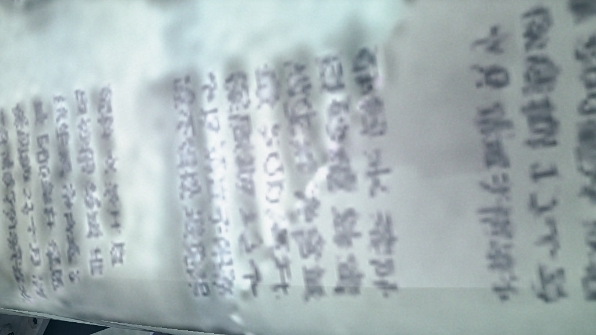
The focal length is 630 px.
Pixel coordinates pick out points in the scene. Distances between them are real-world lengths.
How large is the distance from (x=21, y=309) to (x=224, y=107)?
6.2 cm

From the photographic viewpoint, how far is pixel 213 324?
0.09 metres

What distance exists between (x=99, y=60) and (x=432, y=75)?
0.175 feet

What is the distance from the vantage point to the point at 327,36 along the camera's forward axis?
0.253 ft

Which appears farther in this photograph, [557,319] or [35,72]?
[35,72]

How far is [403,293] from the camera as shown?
0.07 m

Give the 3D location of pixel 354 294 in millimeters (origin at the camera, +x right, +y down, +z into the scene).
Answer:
(7, 16, 77)

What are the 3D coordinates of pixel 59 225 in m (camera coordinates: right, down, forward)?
(-0.039, 0.010, 0.105)

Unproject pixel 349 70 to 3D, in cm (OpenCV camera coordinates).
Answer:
(0.6, -1.2, 7.6)

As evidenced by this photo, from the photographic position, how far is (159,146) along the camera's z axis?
3.63 inches

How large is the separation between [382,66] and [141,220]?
0.04 meters

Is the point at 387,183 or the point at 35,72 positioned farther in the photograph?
the point at 35,72

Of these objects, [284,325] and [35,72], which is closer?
[284,325]

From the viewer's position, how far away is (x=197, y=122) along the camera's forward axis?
0.09m

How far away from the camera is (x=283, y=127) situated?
0.266ft

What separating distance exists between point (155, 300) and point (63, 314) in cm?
2.5

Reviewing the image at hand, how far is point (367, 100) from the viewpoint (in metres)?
0.07

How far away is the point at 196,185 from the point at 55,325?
75.9 cm

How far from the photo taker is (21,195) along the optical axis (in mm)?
109

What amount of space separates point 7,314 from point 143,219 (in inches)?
27.16

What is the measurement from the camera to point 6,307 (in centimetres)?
11.9
